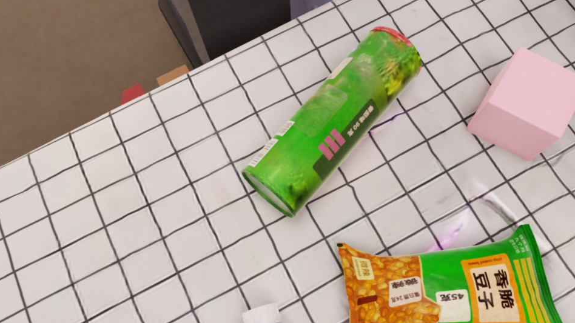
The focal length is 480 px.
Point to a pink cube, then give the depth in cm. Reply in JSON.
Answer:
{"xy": [531, 84], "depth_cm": 43.9}

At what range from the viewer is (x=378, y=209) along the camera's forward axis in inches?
18.75

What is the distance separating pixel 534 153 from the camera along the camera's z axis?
464 mm

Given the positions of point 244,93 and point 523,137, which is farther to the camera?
point 244,93

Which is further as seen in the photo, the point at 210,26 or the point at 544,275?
the point at 210,26

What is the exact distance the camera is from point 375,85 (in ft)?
1.48

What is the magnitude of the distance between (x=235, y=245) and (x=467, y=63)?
0.32m

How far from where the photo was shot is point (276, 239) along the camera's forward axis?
47.1 cm

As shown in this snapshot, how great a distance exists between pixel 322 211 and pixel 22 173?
1.043 ft

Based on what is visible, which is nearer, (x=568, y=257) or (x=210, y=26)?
(x=568, y=257)

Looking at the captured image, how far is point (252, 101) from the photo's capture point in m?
0.52

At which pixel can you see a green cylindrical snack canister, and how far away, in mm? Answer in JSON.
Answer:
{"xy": [347, 113], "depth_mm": 443}

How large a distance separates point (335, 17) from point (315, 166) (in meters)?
0.21

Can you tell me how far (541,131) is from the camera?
1.407 ft

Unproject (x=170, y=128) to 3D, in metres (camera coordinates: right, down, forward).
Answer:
(-0.126, -0.036, 0.515)

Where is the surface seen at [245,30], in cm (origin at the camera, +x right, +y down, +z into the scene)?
(-6.1, -19.4, 70.5)

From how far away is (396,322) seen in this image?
40.5cm

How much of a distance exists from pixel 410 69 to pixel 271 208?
19.6 centimetres

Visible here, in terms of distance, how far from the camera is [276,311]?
1.365ft
